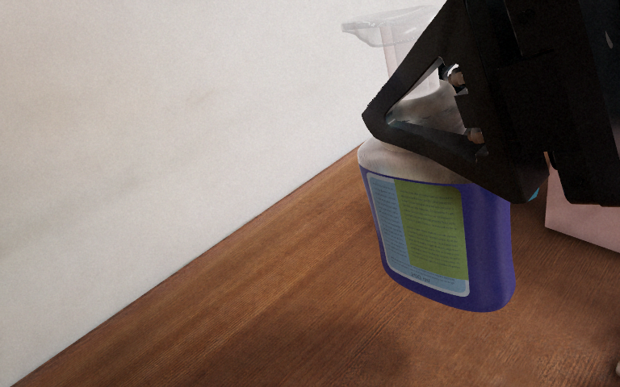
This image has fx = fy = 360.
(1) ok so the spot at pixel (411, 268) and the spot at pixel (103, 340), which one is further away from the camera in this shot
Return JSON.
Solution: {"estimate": "spot at pixel (103, 340)"}
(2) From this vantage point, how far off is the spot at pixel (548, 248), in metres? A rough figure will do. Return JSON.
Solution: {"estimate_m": 0.31}
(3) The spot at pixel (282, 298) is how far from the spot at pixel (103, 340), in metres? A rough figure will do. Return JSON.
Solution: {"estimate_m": 0.19}
